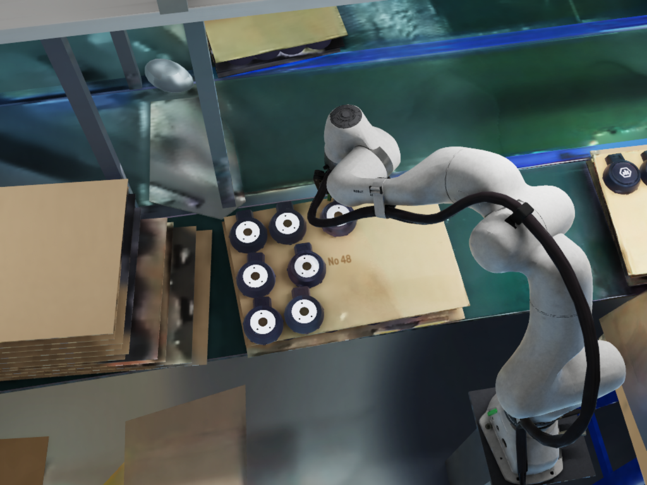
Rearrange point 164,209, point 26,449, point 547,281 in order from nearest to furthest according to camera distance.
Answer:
point 547,281 → point 164,209 → point 26,449

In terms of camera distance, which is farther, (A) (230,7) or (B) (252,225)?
(B) (252,225)

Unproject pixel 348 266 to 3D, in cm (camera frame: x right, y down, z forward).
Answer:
(6.1, 5.8, 185.3)

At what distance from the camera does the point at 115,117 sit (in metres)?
2.135

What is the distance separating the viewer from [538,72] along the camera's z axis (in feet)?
7.330

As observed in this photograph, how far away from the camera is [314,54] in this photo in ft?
7.336

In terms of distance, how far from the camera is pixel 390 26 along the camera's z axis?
2298 millimetres

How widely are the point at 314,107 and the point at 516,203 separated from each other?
986mm

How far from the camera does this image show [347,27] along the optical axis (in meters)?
2.292

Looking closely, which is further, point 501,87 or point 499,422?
point 501,87

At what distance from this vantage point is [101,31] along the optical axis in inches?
42.63

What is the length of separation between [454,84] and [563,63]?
34.2 centimetres

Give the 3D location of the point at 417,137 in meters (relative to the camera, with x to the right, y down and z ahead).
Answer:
(0.264, -0.296, 2.127)

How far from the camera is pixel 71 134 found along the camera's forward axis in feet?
6.916

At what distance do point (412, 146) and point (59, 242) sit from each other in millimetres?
989

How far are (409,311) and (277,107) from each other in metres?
0.735

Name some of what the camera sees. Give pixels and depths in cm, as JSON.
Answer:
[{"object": "round housing", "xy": [239, 237], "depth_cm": 185.3}, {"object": "uncapped housing", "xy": [302, 295], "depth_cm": 178.8}]

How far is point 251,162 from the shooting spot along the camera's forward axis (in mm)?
2081
